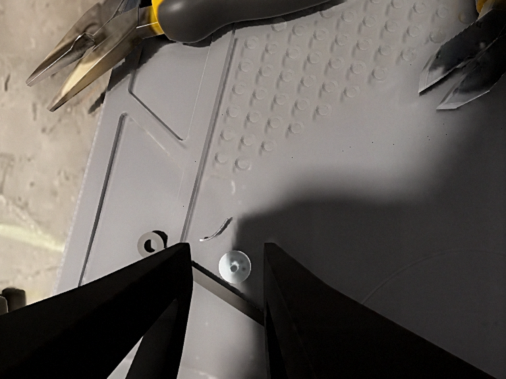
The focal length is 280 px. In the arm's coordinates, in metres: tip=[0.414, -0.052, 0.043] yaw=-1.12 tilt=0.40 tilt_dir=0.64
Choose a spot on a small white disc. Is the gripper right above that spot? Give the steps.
Small white disc: at (232, 260)
Spot straight below the gripper: (239, 246)
Gap right in the picture ≈ -0.002 m
Gap up in the picture ≈ -0.005 m
Picture right, in the arm's axes = (cos(yaw), sin(yaw)) = (cos(-1.12), sin(-1.12)) = (0.436, -0.900)
Picture up, in the arm's axes = (-sin(yaw), cos(yaw)) = (0.900, 0.436)
Move = gap right × picture right + gap up × picture up = -0.002 × (0.436, -0.900) + (-0.005) × (0.900, 0.436) = (-0.005, 0.000) m
New position = tip + move = (0.414, -0.052) + (-0.005, 0.000) = (0.409, -0.052) m
Length of the move = √((-0.005)² + 0.000²) = 0.005 m
Lined up (within 0.02 m)? 0.005 < 0.02, so yes
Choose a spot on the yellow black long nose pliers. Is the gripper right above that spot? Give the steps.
Yellow black long nose pliers: at (116, 17)
Spot straight below the gripper: (239, 246)
Gap right in the picture ≈ -0.038 m
Gap up in the picture ≈ 0.076 m
Picture right, in the arm's axes = (cos(yaw), sin(yaw)) = (cos(-1.12), sin(-1.12)) = (0.436, -0.900)
Picture up, in the arm's axes = (-sin(yaw), cos(yaw)) = (0.900, 0.436)
Move = gap right × picture right + gap up × picture up = -0.038 × (0.436, -0.900) + 0.076 × (0.900, 0.436) = (0.052, 0.067) m
New position = tip + move = (0.414, -0.052) + (0.052, 0.067) = (0.466, 0.015) m
Length of the move = √(0.052² + 0.067²) = 0.085 m
Lined up (within 0.02 m)? 0.085 ≥ 0.02, so no
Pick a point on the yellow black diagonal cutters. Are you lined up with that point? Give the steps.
Yellow black diagonal cutters: at (477, 40)
Spot straight below the gripper: (239, 246)
Gap right in the picture ≈ 0.072 m
Gap up in the picture ≈ 0.063 m
Picture right, in the arm's axes = (cos(yaw), sin(yaw)) = (cos(-1.12), sin(-1.12)) = (0.436, -0.900)
Picture up, in the arm's axes = (-sin(yaw), cos(yaw)) = (0.900, 0.436)
Move = gap right × picture right + gap up × picture up = 0.072 × (0.436, -0.900) + 0.063 × (0.900, 0.436) = (0.088, -0.037) m
New position = tip + move = (0.414, -0.052) + (0.088, -0.037) = (0.502, -0.089) m
Length of the move = √(0.088² + (-0.037)²) = 0.095 m
Lined up (within 0.02 m)? 0.095 ≥ 0.02, so no
